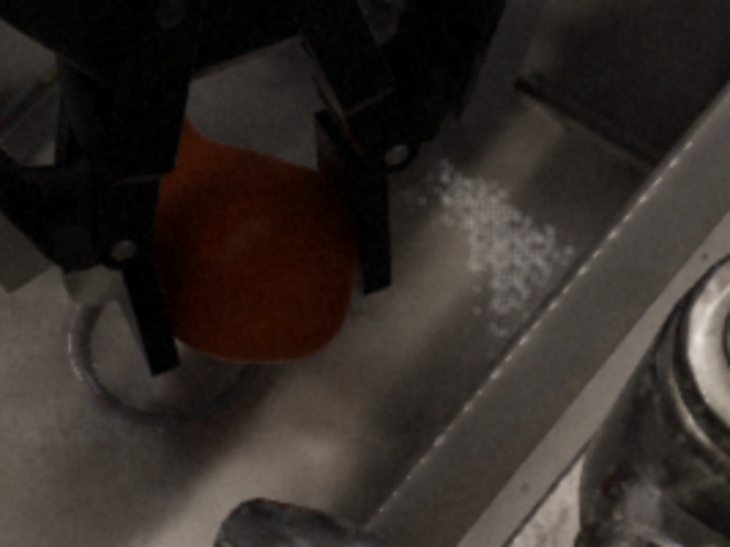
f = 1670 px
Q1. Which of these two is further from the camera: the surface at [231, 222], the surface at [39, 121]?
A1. surface at [39, 121]

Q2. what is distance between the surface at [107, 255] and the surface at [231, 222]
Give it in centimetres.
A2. 3.4

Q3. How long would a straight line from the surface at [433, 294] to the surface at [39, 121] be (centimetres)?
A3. 10.7

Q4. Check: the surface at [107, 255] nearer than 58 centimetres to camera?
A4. yes

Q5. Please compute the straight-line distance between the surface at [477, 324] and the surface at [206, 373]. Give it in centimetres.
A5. 6.1

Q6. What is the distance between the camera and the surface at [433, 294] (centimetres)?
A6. 38.1

